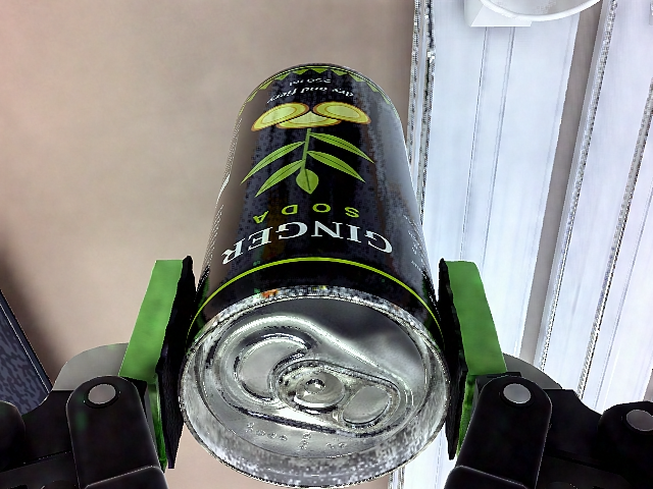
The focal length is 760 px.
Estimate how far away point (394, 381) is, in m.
0.147
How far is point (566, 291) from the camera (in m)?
0.391
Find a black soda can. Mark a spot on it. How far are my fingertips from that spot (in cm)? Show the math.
Where the fingertips would meet: pixel (316, 286), depth ≈ 17.3 cm
Black soda can: pixel (282, 262), depth ≈ 13.8 cm
Forward = object depth − fingertip depth = 13.8 − 17.3 = -3.5 cm
Right of the fingertips ≈ -0.6 cm
Down from the fingertips ≈ -0.6 cm
Distance = √(forward² + right² + down²) = √((-3.5)² + (-0.6)² + (-0.6)²) = 3.6 cm
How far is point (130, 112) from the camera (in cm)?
34.9
